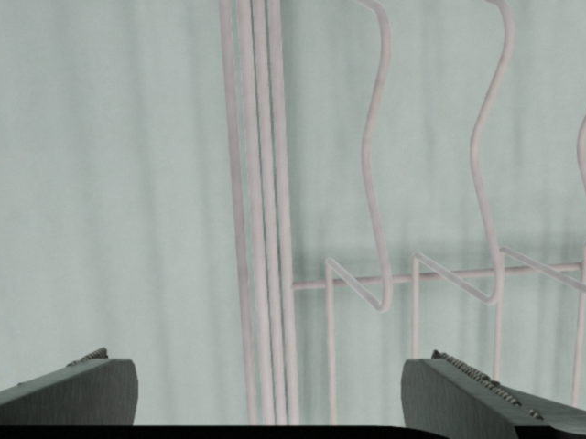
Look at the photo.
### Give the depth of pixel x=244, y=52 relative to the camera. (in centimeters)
Around 18.6 cm.

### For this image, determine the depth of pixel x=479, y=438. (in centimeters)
Around 9.5 cm.

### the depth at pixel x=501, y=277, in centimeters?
Around 21.2 cm.

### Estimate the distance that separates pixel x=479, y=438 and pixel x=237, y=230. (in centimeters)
Around 7.9 cm.

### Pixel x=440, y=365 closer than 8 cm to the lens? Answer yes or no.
No.

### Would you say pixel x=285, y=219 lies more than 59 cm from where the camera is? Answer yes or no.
No.

